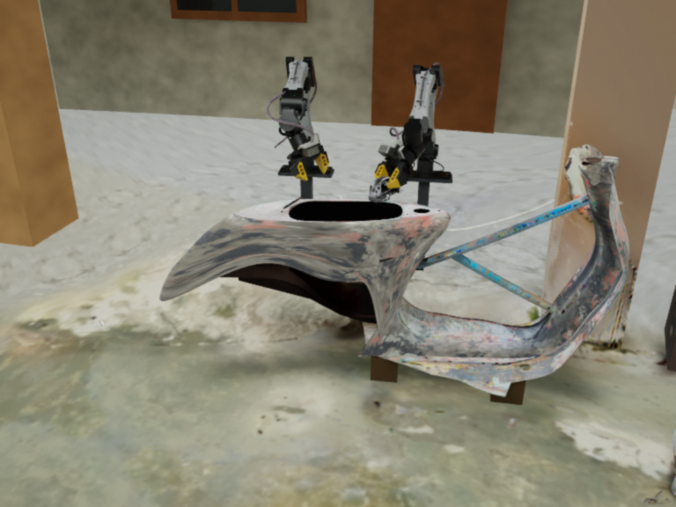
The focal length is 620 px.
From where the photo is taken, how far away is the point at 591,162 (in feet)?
5.796

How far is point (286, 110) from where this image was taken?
1.890m

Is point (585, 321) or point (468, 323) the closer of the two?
point (585, 321)

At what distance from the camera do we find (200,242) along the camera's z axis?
2.032m

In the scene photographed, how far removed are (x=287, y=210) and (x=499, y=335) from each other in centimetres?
80.1

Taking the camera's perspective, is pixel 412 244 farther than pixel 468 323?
No

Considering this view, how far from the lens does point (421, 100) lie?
203.7cm

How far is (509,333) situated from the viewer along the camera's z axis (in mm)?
2034

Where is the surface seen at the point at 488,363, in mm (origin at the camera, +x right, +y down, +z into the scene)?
(489, 355, 2003)

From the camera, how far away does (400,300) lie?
2.013 metres

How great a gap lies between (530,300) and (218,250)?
3.309 ft

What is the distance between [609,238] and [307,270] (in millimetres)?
909

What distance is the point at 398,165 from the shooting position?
192.7 centimetres

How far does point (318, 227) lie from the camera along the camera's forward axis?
185.8 centimetres

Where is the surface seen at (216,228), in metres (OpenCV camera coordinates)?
(-0.395, -0.081, 2.003)

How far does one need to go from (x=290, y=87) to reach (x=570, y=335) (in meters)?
1.201

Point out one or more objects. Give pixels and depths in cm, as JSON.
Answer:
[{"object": "rounded grey metal component", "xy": [378, 194], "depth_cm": 190.9}]
